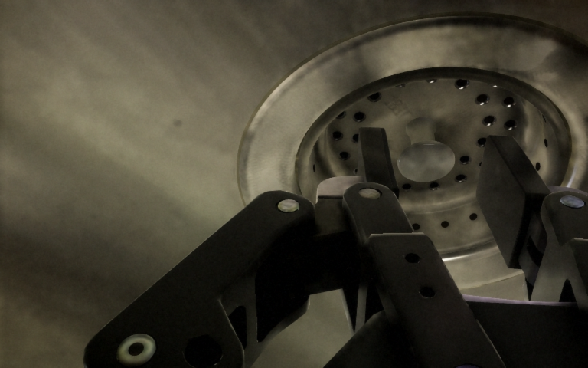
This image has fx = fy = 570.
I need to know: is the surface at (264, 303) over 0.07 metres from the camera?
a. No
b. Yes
b. Yes

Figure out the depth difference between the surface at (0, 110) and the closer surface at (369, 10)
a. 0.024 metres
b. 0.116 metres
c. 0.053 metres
a. 0.024 metres

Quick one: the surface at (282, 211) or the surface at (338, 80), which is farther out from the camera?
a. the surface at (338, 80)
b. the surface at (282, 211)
a. the surface at (338, 80)

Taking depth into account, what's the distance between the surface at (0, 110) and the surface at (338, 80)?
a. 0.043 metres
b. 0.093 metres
b. 0.093 metres

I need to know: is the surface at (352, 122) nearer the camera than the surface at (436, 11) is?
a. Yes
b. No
b. No

